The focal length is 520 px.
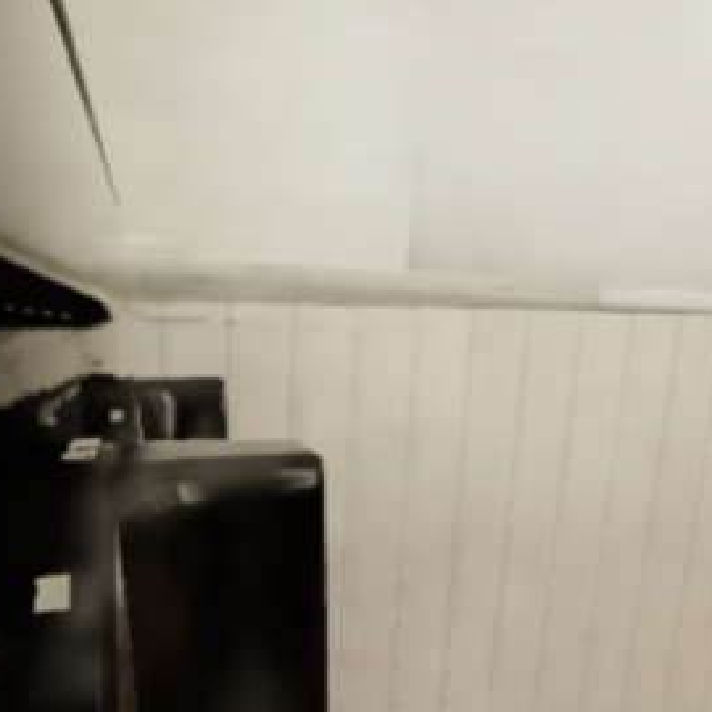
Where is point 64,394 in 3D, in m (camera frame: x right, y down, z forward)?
(-0.063, 0.009, 0.099)

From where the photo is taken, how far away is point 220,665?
0.058 m

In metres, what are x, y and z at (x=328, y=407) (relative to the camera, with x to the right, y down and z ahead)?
(-0.030, 0.043, 0.369)

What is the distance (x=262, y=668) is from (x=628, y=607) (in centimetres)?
51.0

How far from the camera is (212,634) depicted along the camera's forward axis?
57 millimetres

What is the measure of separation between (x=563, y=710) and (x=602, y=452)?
0.229m

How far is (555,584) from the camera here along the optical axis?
17.66 inches

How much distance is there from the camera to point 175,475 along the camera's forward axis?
2.19 inches

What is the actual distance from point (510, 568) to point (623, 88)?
0.362 metres

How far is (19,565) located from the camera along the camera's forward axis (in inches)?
1.58

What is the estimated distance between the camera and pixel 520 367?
1.393ft

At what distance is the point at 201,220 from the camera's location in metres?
0.334

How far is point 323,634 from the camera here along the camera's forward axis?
6.5 cm

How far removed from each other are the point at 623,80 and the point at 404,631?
0.433 m

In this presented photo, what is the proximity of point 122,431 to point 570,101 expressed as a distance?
1.339 ft

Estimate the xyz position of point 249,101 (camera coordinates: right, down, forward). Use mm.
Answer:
(-78, -153, 344)

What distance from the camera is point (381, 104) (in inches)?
14.82
